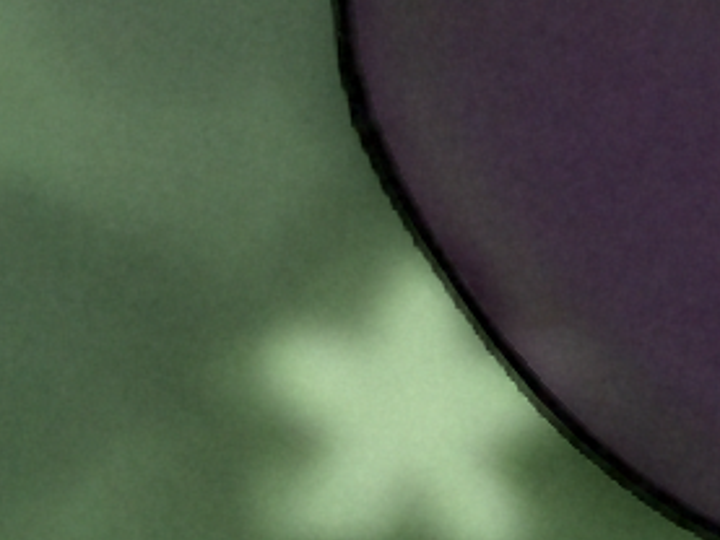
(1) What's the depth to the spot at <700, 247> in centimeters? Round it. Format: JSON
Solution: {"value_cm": 36}
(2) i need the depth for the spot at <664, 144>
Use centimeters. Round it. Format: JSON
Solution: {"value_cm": 36}
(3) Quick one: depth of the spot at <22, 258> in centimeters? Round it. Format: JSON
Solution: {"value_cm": 35}
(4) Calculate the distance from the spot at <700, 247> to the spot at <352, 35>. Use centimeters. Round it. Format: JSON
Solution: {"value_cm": 3}
